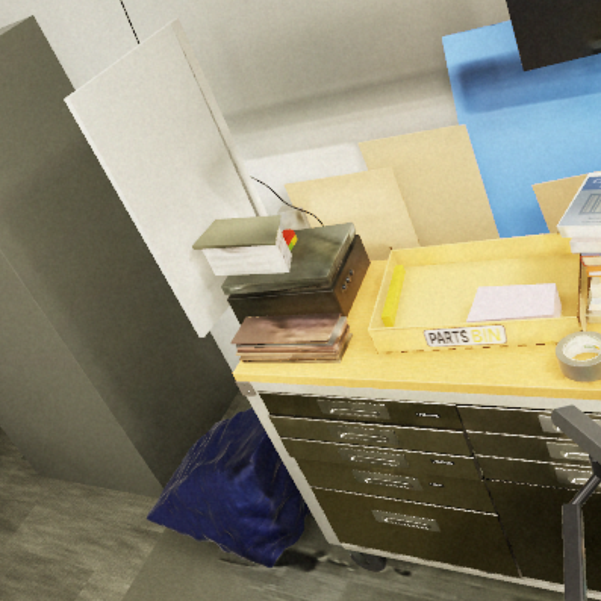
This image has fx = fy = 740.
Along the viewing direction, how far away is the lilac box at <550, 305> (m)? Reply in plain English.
The lilac box at <550, 305> sits 1.77 m from the camera.

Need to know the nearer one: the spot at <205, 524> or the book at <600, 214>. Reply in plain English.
Of the spot at <205, 524> and the book at <600, 214>, the one in front from the camera's view is the book at <600, 214>.

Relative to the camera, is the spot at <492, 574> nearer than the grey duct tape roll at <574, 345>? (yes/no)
no

